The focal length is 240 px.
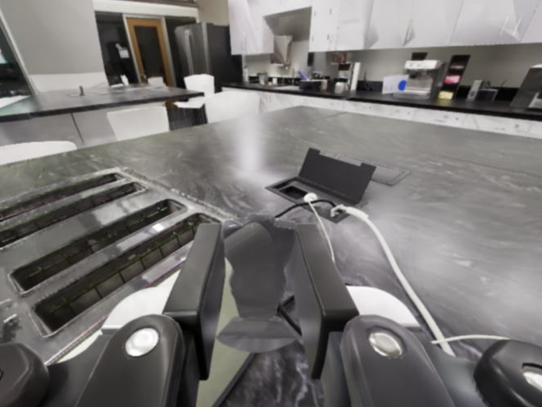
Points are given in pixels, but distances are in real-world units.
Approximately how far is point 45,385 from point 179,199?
23.9cm

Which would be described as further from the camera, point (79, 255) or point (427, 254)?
point (427, 254)

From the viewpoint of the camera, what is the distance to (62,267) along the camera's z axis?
18.9cm

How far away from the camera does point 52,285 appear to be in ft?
0.494

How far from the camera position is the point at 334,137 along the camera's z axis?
107.3 cm

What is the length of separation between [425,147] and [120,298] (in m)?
1.079

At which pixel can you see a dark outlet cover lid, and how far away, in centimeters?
(343, 183), 62.9 centimeters

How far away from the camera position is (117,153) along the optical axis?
35.53 inches

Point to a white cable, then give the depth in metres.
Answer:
(425,313), 0.324 metres

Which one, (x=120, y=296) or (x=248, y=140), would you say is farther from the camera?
(x=248, y=140)

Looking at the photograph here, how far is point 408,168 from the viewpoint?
778 mm

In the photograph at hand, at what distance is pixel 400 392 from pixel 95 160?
3.471 feet

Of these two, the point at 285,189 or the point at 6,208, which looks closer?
the point at 6,208

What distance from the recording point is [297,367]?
0.272 m

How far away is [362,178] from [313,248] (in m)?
0.578

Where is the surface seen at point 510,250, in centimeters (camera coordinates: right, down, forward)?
(42.1, 8.5, 45.6)

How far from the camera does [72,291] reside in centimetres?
15.4

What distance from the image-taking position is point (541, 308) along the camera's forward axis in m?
0.352

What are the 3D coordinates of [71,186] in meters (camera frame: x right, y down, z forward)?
(-0.245, -0.020, 0.281)
